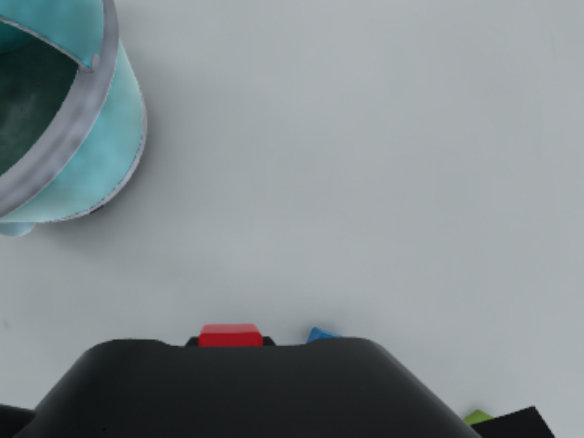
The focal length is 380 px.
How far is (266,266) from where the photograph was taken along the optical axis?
24.6cm

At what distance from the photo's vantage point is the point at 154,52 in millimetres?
246

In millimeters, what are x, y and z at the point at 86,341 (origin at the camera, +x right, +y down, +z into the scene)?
(-135, 84, 217)

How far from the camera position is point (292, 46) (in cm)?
26.6

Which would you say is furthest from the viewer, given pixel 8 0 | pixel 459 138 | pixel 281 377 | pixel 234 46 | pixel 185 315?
pixel 459 138

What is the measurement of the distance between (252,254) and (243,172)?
0.05 meters

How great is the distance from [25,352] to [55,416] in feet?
0.85

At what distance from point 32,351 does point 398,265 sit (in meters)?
0.27

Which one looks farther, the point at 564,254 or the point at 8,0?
the point at 564,254

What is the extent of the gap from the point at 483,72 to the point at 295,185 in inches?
8.35

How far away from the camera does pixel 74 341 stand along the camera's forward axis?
21.5 cm

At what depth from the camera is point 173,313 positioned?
0.758 ft

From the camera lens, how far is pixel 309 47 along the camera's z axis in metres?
0.27

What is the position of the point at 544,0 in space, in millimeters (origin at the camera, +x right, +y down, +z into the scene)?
(322, -260, 342)

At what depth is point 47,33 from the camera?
8.7cm

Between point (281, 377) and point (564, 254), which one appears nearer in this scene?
point (281, 377)

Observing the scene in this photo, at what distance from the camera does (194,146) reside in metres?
0.24

